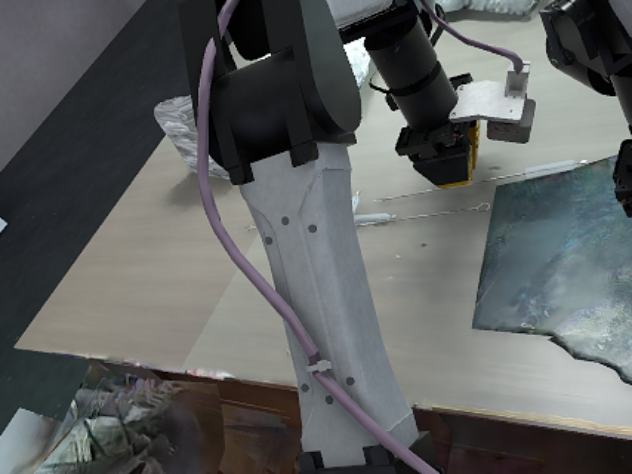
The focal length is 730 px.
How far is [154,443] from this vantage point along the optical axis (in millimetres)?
1192

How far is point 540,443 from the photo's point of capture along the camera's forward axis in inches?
51.90

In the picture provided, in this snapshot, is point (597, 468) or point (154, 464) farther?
point (597, 468)

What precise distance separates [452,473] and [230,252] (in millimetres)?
1055

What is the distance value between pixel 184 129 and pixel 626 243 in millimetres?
645

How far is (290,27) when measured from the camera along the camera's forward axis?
43.7 centimetres

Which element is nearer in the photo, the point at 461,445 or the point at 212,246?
the point at 212,246

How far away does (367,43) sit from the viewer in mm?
706

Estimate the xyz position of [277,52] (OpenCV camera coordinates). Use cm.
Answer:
(-2.4, -11.3, 44.6)

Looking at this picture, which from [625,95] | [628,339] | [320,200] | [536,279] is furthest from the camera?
[536,279]

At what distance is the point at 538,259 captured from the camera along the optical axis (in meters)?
0.70

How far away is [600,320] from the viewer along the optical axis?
62.0 centimetres

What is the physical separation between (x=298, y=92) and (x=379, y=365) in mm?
175

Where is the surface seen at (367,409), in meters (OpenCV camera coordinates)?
(0.031, 0.102, 0.436)

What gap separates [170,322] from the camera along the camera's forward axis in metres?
0.95

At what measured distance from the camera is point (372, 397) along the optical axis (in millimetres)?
438

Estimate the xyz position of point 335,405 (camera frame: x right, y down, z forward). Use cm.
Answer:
(1.2, 10.1, 44.2)

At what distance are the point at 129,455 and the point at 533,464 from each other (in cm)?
69.8

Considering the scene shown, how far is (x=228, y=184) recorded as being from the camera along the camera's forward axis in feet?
3.66

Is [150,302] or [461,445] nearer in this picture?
[150,302]

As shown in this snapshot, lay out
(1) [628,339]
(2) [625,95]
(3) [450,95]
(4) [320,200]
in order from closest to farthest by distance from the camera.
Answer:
(4) [320,200]
(2) [625,95]
(1) [628,339]
(3) [450,95]

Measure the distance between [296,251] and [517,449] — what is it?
1034mm

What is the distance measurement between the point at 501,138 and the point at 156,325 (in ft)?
1.66
